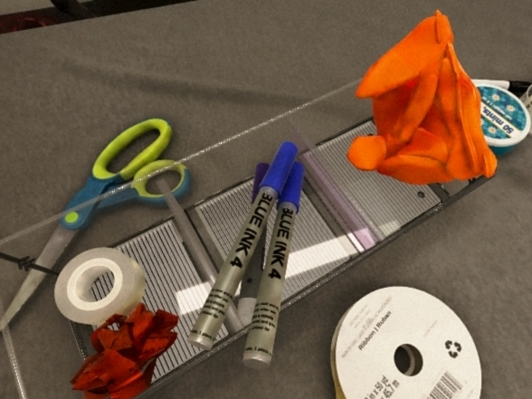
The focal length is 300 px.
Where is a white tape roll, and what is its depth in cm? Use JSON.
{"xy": [73, 286], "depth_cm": 20.9}
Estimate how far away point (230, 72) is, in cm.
32.5
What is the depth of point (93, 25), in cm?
34.2
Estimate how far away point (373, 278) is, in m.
0.247
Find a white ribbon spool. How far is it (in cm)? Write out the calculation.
Position in the image: (382, 322)
Endpoints: (331, 367), (480, 367)
Apparent size = 480 - 331 = 149 px
Real size ≈ 10.1 cm
Depth = focal length × real size / apparent size = 300 × 10.1 / 149 = 20.3 cm
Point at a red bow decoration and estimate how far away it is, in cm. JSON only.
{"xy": [134, 365], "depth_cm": 17.1}
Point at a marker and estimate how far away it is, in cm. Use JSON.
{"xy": [212, 313], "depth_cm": 16.7}
